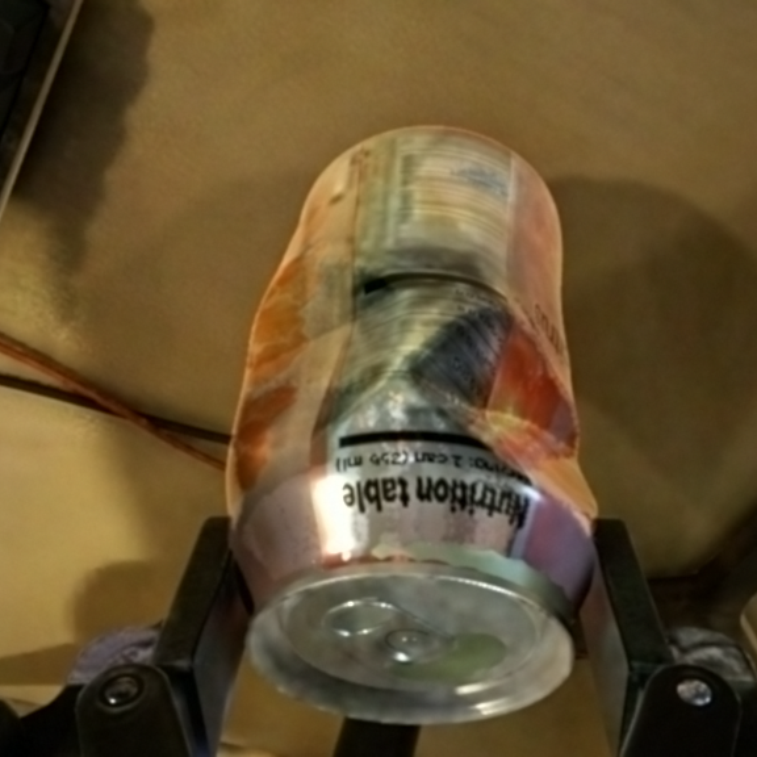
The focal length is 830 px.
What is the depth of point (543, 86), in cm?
23.1
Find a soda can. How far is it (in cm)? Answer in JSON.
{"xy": [371, 605], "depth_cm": 12.6}
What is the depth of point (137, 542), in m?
0.395
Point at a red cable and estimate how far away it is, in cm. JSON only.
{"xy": [220, 465], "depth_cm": 33.9}
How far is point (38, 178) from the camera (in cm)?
25.2
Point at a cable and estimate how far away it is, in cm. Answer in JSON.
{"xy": [38, 389], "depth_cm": 31.2}
